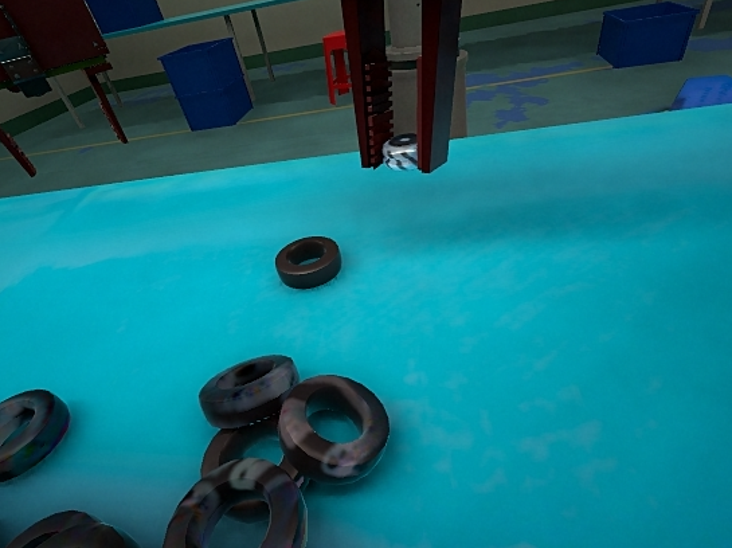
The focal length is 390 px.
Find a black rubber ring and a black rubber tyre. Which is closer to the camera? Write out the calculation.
Black rubber ring: at (54, 417), depth ≈ 15.5 cm
Black rubber tyre: at (318, 270), depth ≈ 20.0 cm
Comparison: 15.5 < 20.0
Answer: black rubber ring
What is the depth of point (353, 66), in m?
0.165
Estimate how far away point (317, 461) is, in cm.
11.2
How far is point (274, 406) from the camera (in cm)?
13.2
